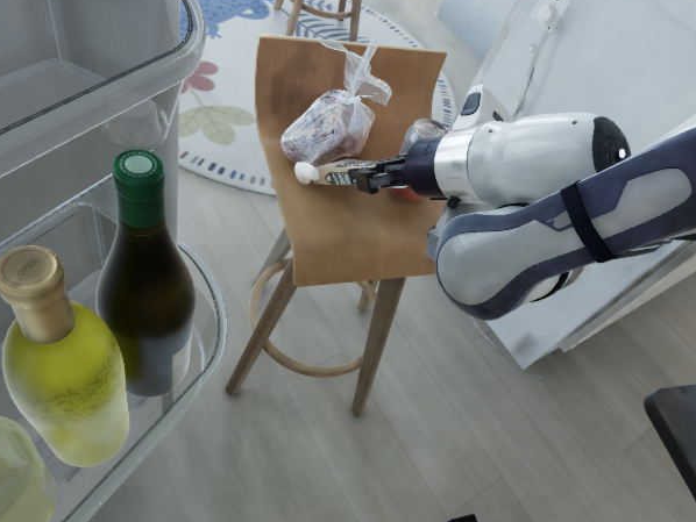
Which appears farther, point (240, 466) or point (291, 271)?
point (240, 466)

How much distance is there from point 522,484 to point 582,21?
3.449 ft

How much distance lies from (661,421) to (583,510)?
2.807 ft

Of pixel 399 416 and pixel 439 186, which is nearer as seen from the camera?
pixel 439 186

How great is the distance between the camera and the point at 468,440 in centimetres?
124.2

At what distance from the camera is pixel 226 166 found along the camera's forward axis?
1.570 m

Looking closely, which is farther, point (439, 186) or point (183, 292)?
point (439, 186)

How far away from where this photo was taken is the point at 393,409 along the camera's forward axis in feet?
4.056

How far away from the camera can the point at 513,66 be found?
116.7cm

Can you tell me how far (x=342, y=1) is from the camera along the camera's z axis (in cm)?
224.6

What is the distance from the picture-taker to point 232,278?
4.389ft

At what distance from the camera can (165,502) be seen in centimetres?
98.3

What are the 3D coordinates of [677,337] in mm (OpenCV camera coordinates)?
(1108, 258, 1672)

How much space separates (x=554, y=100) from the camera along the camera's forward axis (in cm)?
110.7

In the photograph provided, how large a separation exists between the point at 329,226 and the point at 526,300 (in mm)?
347

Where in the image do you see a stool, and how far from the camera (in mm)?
(355, 22), 2062 mm

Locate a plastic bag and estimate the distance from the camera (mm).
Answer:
(333, 130), 757 mm

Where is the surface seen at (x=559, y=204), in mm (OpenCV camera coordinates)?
(161, -43, 379)

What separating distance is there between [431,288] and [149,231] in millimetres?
1259

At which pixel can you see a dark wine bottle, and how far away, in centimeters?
[156,299], 35.1 centimeters

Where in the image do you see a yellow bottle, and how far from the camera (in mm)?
(68, 395), 303 mm
